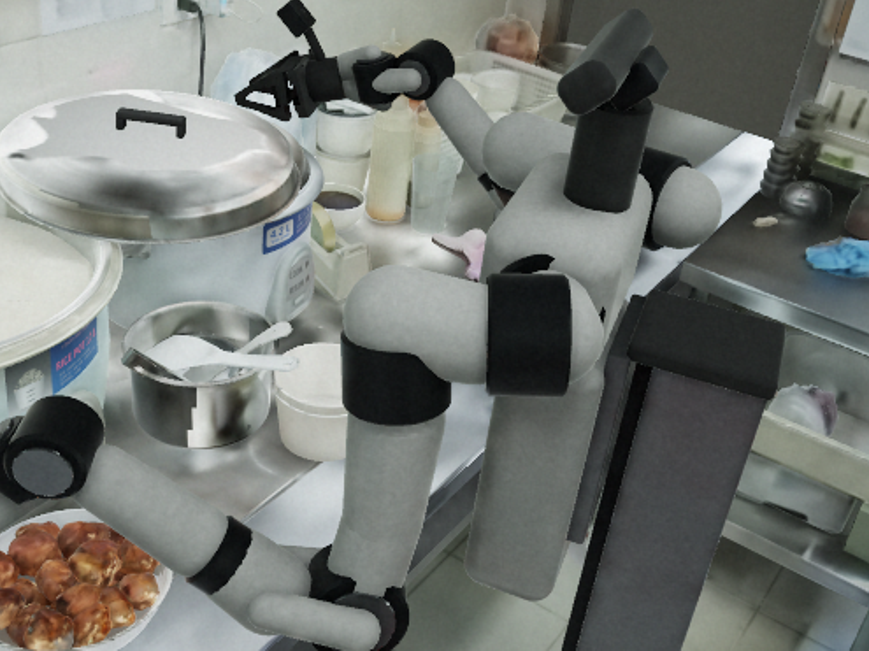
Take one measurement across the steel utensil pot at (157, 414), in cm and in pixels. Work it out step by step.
True size ≈ 17.5 cm
Edge pixels: (131, 407), (268, 409)
Apparent size = √((268 - 131)² + (409 - 407)²) = 137 px
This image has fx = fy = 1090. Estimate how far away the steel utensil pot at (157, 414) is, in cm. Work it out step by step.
Distance = focal length · true size / apparent size = 1090 · 17.5 / 137 = 139.2 cm
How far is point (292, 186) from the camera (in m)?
1.470
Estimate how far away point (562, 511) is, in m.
1.020
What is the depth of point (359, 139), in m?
2.023
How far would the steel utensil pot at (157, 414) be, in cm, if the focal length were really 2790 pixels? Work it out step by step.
Distance = focal length · true size / apparent size = 2790 · 17.5 / 137 = 356.4 cm
